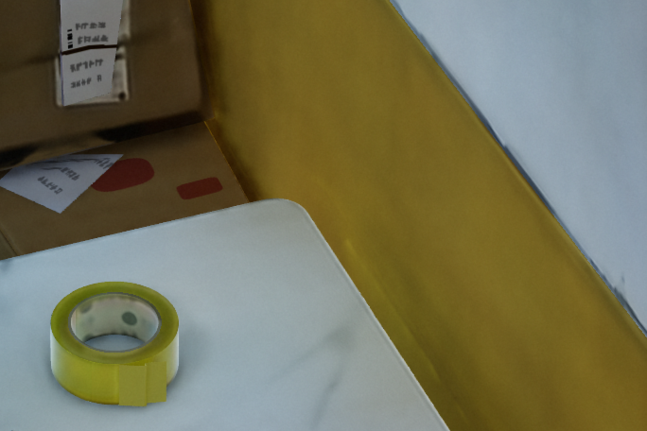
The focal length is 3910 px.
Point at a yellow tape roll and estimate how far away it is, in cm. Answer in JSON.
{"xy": [154, 367], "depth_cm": 332.6}
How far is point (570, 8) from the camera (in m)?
3.069
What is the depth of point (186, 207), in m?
3.833
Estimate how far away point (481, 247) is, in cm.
336.6
